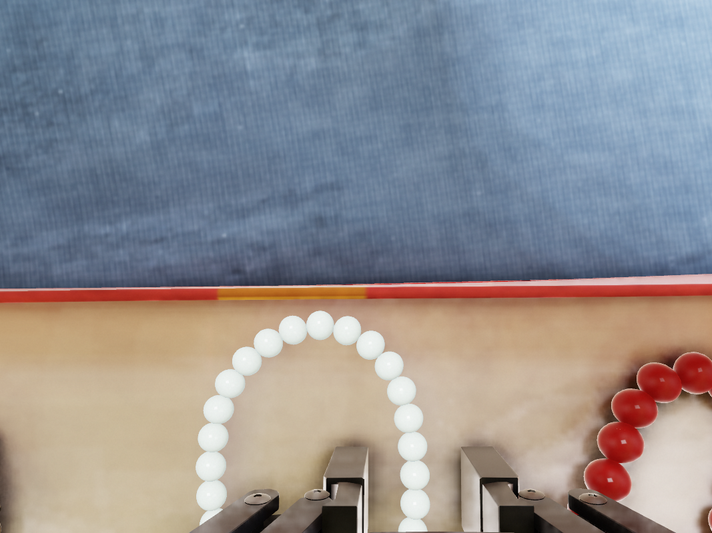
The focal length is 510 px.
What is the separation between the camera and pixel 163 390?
12.1cm

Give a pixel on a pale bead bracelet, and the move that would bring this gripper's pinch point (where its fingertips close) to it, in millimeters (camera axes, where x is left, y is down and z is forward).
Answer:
(215, 431), offset (44, -13, 1)

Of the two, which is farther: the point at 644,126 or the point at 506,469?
the point at 644,126

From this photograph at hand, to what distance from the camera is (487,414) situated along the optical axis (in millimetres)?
117

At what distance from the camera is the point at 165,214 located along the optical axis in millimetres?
131

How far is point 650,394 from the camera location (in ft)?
0.35

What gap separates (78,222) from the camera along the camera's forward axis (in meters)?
0.13

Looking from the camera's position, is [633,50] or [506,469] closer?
[506,469]

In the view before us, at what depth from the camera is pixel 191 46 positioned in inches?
5.07

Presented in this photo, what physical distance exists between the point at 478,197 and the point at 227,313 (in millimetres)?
67

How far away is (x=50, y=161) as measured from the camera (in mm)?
131

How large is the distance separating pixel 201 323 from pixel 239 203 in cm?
3.1

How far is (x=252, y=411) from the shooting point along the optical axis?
120 mm

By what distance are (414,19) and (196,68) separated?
5.6cm

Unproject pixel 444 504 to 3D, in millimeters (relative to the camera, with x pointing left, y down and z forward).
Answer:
(-21, 55, 116)

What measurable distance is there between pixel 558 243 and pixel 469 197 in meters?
0.03

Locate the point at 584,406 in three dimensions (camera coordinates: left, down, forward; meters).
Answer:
(-0.053, 0.033, 0.116)
